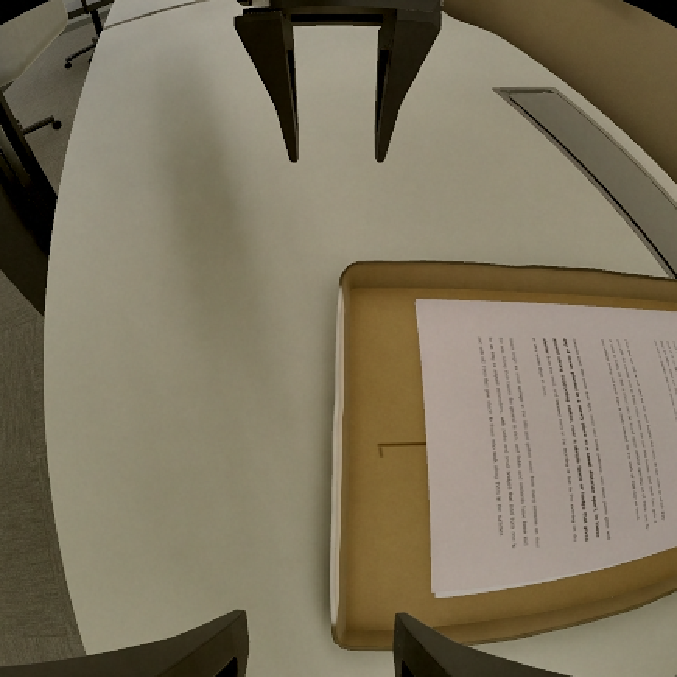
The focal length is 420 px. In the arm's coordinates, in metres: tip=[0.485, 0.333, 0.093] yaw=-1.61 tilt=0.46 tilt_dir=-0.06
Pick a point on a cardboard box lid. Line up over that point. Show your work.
Cardboard box lid: pixel (385, 466)
Spot straight below the gripper: (327, 587)
Offset right in the picture ≈ 0.037 m
Offset up in the picture ≈ 0.079 m
Picture right, in the arm's axes = (cos(yaw), sin(yaw)) = (cos(-1.61), sin(-1.61)) = (-0.039, -0.999)
Picture up, in the arm's axes = (-sin(yaw), cos(yaw)) = (0.999, -0.039)
Move = offset right × picture right + offset up × picture up = 0.037 × (-0.039, -0.999) + 0.079 × (0.999, -0.039) = (0.077, -0.040) m
Goal = tip + move = (0.485, 0.333) + (0.077, -0.040) = (0.562, 0.293) m
Distance to move = √(0.077² + (-0.040)²) = 0.087 m
Lined up before moving (within 0.02 m)? 0.087 ≥ 0.02, so no
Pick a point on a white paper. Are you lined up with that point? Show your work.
White paper: pixel (610, 392)
Spot straight below the gripper: (327, 587)
Offset right in the picture ≈ 0.219 m
Offset up in the picture ≈ 0.122 m
Picture right, in the arm's axes = (cos(yaw), sin(yaw)) = (cos(-1.61), sin(-1.61)) = (-0.039, -0.999)
Picture up, in the arm's axes = (-sin(yaw), cos(yaw)) = (0.999, -0.039)
Move = offset right × picture right + offset up × picture up = 0.219 × (-0.039, -0.999) + 0.122 × (0.999, -0.039) = (0.113, -0.224) m
Goal = tip + move = (0.485, 0.333) + (0.113, -0.224) = (0.598, 0.109) m
Distance to move = √(0.113² + (-0.224)²) = 0.251 m
Lined up (within 0.02 m)? 0.251 ≥ 0.02, so no
